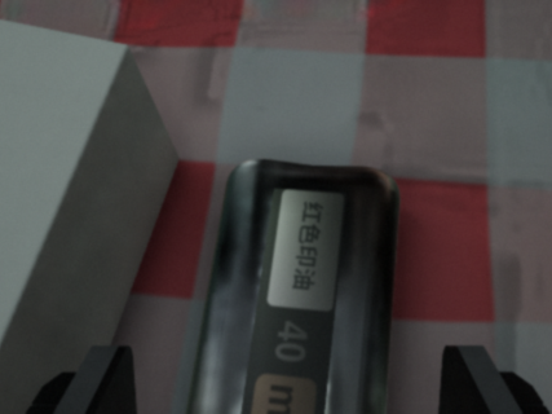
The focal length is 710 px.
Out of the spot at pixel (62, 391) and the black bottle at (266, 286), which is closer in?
The spot at pixel (62, 391)

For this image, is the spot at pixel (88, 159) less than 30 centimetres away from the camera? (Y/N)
Y

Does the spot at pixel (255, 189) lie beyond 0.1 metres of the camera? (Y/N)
Y

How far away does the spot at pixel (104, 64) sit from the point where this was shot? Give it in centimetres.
Around 16.0 centimetres

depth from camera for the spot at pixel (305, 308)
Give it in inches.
Around 6.4 inches

